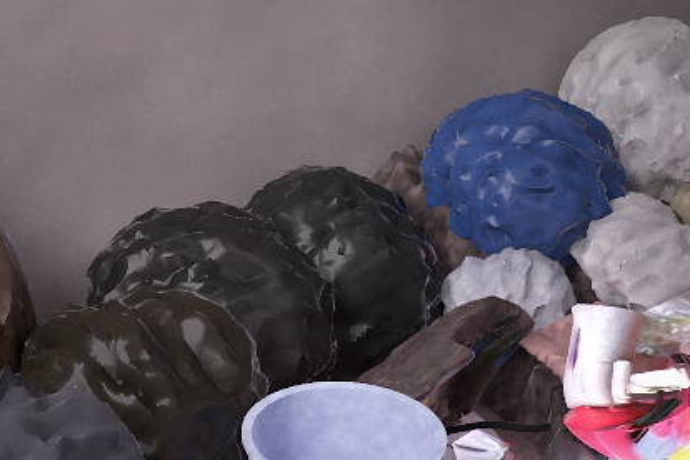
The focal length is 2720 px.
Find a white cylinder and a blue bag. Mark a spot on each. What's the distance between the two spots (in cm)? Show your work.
White cylinder: at (592, 374), depth ≈ 393.2 cm
Blue bag: at (499, 189), depth ≈ 413.8 cm
Gap across the image ≈ 29.2 cm
Depth gap = 413.8 - 393.2 = 20.6 cm
Total distance = sqrt(gap across the image^2 + depth gap^2) = sqrt(29.2^2 + 20.6^2) = 35.7 cm
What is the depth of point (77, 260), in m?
4.181
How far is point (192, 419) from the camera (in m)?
3.516
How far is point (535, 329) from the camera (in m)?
4.128
